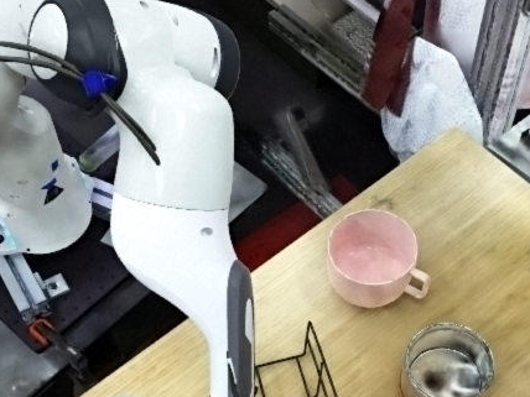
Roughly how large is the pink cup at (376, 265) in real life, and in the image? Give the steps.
Real size ~ 14.0 cm
Endpoints: (366, 209), (384, 305)
Size in pixels = sqrt((384 - 366)**2 + (305 - 209)**2) = 98 px
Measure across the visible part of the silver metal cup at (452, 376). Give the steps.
Real size ~ 11.2 cm
Endpoints: (403, 360), (488, 388)
Size in pixels = sqrt((488 - 403)**2 + (388 - 360)**2) = 89 px
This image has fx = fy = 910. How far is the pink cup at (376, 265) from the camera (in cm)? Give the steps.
Distance from the camera = focal length * real size / size in pixels = 910 * 14.0 / 98 = 130.0 cm
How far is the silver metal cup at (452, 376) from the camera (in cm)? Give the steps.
Distance from the camera = focal length * real size / size in pixels = 910 * 11.2 / 89 = 114.5 cm
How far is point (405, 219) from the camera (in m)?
1.405
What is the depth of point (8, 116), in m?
1.119
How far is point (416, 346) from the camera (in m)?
1.225
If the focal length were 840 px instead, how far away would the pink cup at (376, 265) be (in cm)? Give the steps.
Distance from the camera = focal length * real size / size in pixels = 840 * 14.0 / 98 = 120.0 cm
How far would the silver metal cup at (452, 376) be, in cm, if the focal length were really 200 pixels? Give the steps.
Distance from the camera = focal length * real size / size in pixels = 200 * 11.2 / 89 = 25.2 cm
